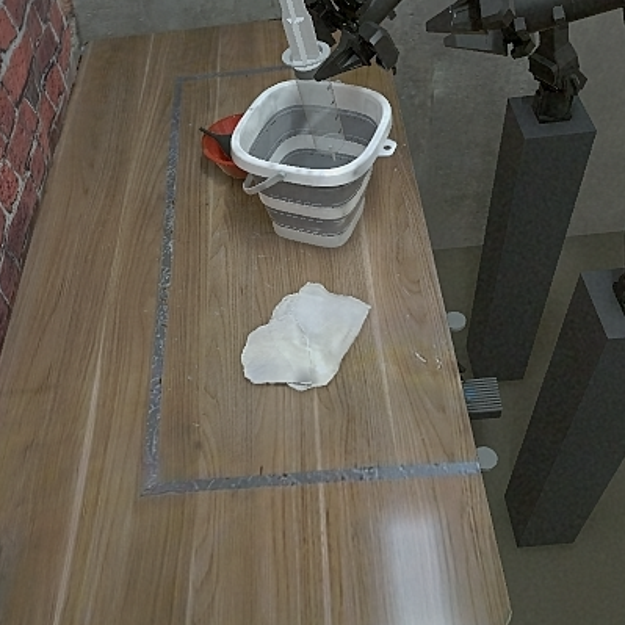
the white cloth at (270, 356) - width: 134 millimetres
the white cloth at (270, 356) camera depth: 1069 millimetres
